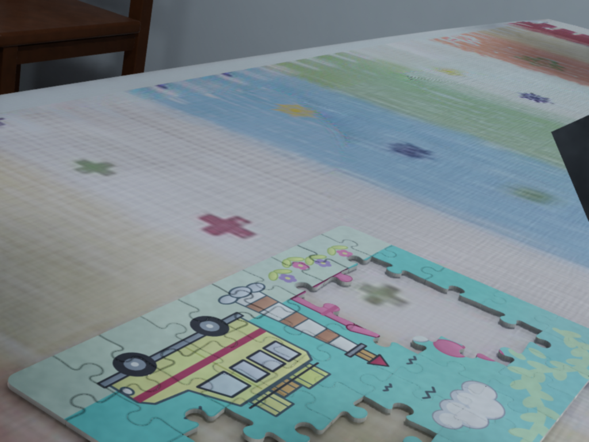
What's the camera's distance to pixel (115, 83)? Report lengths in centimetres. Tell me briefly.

I'd estimate 44.7cm.

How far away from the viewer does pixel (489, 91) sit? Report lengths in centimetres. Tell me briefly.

The camera is 58.6cm from pixel (489, 91).

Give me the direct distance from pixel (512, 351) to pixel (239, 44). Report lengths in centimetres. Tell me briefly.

About 181.8cm apart.

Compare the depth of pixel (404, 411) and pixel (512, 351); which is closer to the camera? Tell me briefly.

Going with pixel (404, 411).

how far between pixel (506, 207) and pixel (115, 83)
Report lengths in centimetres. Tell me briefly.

My estimate is 19.4cm.

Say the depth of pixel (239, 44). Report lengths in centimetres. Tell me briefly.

The camera is 202.3cm from pixel (239, 44).

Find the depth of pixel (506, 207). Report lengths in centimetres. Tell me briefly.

Its depth is about 38.6cm.

